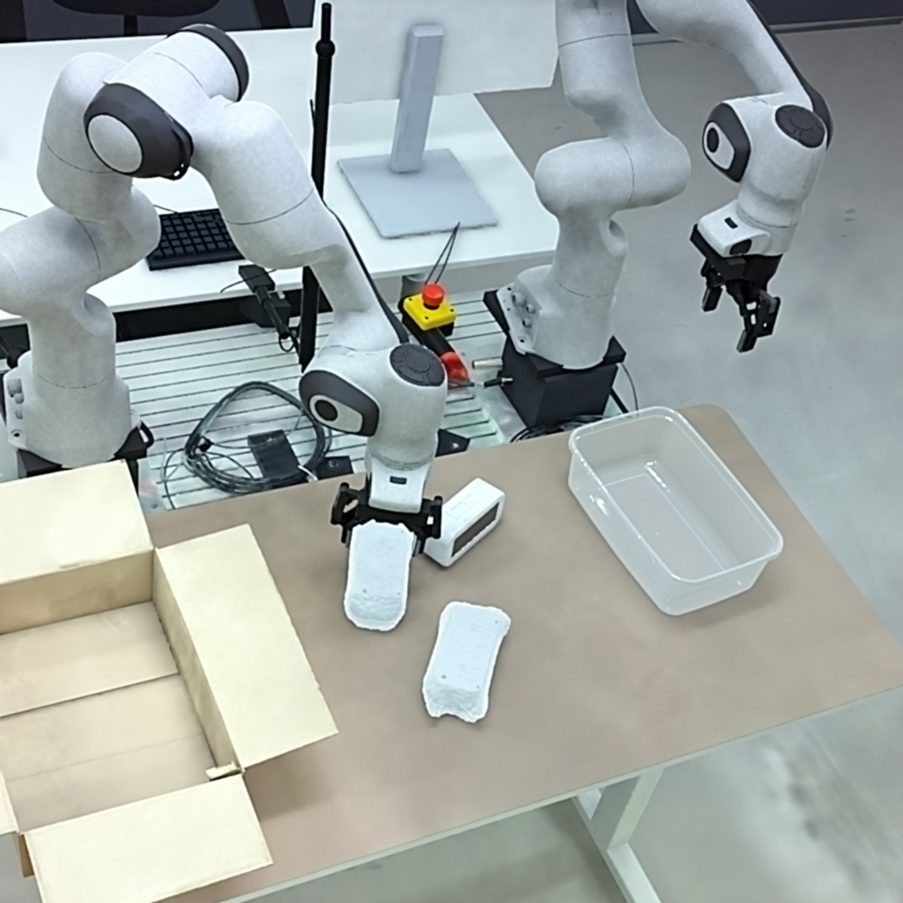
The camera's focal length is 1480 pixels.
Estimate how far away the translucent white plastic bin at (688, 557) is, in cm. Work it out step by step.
Physical span ~ 33.5 cm
Edges: (599, 420), (738, 593)
Apparent span = sqrt((738 - 599)**2 + (593 - 420)**2) = 222 px
Depth = focal length * physical span / apparent span = 1480 * 33.5 / 222 = 223.3 cm
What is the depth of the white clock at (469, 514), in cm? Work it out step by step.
Physical span ~ 14.0 cm
Edges: (426, 552), (498, 490)
Apparent span = sqrt((498 - 426)**2 + (552 - 490)**2) = 95 px
Depth = focal length * physical span / apparent span = 1480 * 14.0 / 95 = 218.1 cm
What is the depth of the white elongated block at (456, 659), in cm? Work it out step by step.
Physical span ~ 8.1 cm
Edges: (433, 653), (492, 669)
Apparent span = sqrt((492 - 433)**2 + (669 - 653)**2) = 61 px
Depth = focal length * physical span / apparent span = 1480 * 8.1 / 61 = 196.5 cm
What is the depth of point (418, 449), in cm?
183.1
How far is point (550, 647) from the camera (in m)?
2.051
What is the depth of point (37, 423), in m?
2.043
